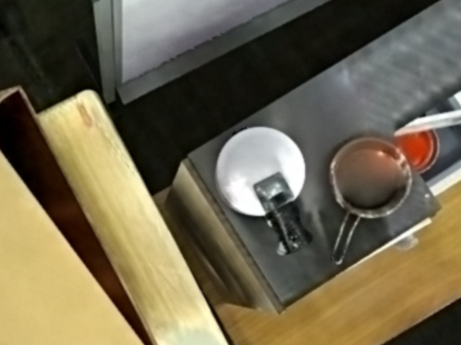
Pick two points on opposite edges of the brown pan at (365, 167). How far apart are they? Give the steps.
True size ~ 10.9 cm
Opposite edges: (337, 201), (406, 199)
Apparent size = sqrt((406 - 337)**2 + (201 - 199)**2) = 69 px
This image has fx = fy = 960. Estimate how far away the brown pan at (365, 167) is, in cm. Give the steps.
Depth = focal length * true size / apparent size = 960 * 10.9 / 69 = 151.7 cm
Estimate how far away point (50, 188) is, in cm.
173.9
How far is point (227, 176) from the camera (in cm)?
143.9
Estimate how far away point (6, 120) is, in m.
1.75
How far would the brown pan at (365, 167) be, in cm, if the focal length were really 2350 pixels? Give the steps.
Depth = focal length * true size / apparent size = 2350 * 10.9 / 69 = 371.2 cm
